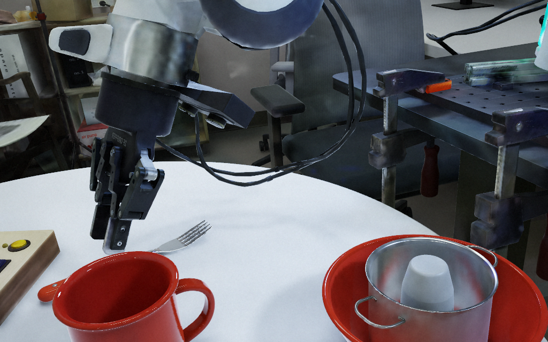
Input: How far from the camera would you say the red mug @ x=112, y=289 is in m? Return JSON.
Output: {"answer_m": 0.406}
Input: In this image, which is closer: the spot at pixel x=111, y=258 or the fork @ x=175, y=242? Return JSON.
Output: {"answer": "spot at pixel x=111, y=258"}
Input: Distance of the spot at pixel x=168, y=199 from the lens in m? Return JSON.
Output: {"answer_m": 0.673}
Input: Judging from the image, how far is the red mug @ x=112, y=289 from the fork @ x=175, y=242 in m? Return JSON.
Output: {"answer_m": 0.161}
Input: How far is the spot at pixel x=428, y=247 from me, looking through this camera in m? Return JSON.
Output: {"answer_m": 0.407}
